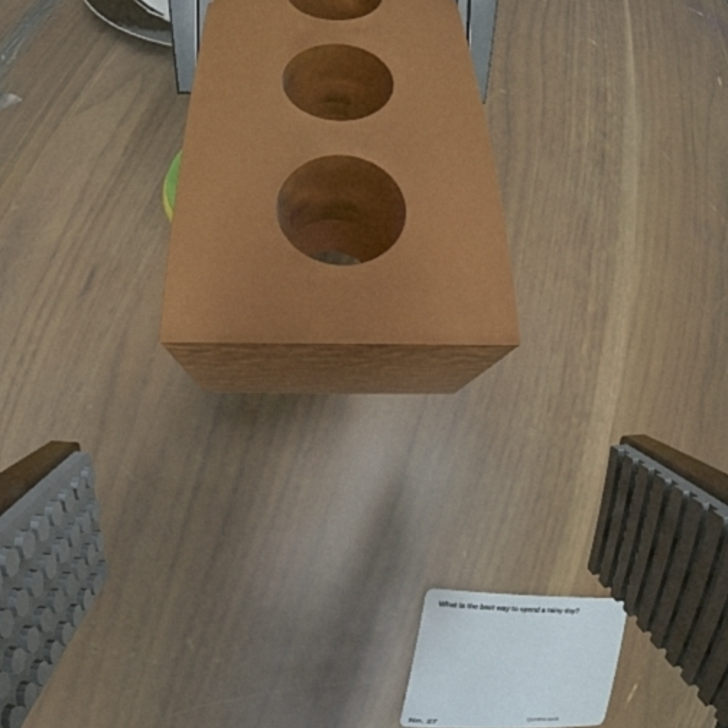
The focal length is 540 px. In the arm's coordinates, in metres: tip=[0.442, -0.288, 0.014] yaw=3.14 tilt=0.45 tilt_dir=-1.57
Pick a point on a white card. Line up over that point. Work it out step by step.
White card: pixel (458, 657)
Going straight down, the gripper lands at: (326, 502)
Offset right in the picture ≈ 0.048 m
Offset up in the picture ≈ -0.060 m
Picture right, in the arm's axes = (cos(yaw), sin(yaw)) = (cos(3.14), sin(3.14)) = (-1.000, 0.002)
Picture up, in the arm's axes = (-sin(yaw), cos(yaw)) = (-0.002, -1.000)
Move = offset right × picture right + offset up × picture up = 0.048 × (-1.000, 0.002) + (-0.060) × (-0.002, -1.000) = (-0.048, 0.060) m
New position = tip + move = (0.442, -0.288) + (-0.048, 0.060) = (0.394, -0.228) m
Length of the move = √((-0.048)² + 0.060²) = 0.077 m
Lined up before moving (within 0.02 m)? 0.077 ≥ 0.02, so no
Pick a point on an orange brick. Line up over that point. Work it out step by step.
Orange brick: pixel (380, 62)
Going straight down, the gripper lands at: (326, 502)
Offset right in the picture ≈ 0.006 m
Offset up in the picture ≈ 0.076 m
Picture right, in the arm's axes = (cos(yaw), sin(yaw)) = (cos(3.14), sin(3.14)) = (-1.000, 0.002)
Picture up, in the arm's axes = (-sin(yaw), cos(yaw)) = (-0.002, -1.000)
Move = offset right × picture right + offset up × picture up = 0.006 × (-1.000, 0.002) + 0.076 × (-0.002, -1.000) = (-0.006, -0.076) m
New position = tip + move = (0.442, -0.288) + (-0.006, -0.076) = (0.436, -0.364) m
Length of the move = √((-0.006)² + (-0.076)²) = 0.076 m
Lined up before moving (within 0.02 m)? 0.076 ≥ 0.02, so no
